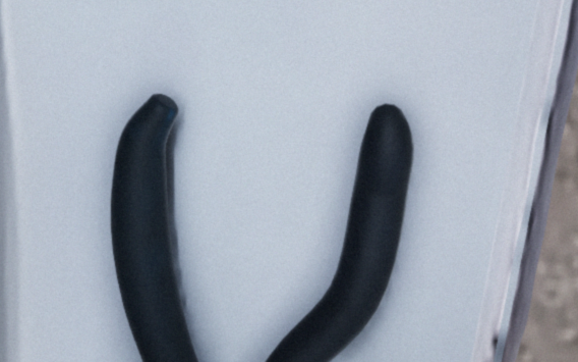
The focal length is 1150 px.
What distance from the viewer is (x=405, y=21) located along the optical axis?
0.713 feet

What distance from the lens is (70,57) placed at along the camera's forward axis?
0.23 meters

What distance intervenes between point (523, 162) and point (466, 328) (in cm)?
3.6

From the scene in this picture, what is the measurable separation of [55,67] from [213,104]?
0.03 metres

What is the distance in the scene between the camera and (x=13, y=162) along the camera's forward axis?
232mm

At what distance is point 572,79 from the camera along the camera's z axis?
8.85 inches

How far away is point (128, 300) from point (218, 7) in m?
0.06

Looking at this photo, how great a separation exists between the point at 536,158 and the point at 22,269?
4.19 inches

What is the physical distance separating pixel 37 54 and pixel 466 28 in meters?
0.08

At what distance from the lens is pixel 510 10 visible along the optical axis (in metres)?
0.21

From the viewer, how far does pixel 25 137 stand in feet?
0.76

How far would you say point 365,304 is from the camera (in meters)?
0.22

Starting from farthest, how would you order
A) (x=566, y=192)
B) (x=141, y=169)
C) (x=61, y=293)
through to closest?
(x=566, y=192)
(x=61, y=293)
(x=141, y=169)

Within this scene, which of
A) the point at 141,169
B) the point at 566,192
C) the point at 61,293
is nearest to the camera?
the point at 141,169

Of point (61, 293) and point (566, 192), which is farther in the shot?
point (566, 192)

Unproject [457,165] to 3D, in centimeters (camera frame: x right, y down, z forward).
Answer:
(3.2, -0.3, 22.4)

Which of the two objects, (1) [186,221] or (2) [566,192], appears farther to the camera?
(2) [566,192]

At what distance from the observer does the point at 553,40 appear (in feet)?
0.71

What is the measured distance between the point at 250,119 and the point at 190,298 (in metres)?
0.04

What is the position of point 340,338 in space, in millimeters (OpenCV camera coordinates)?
(10, 30, 224)

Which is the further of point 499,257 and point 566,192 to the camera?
point 566,192

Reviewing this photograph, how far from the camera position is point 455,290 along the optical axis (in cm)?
23.1

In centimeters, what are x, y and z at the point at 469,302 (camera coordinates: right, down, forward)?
(3.6, 2.4, 23.2)
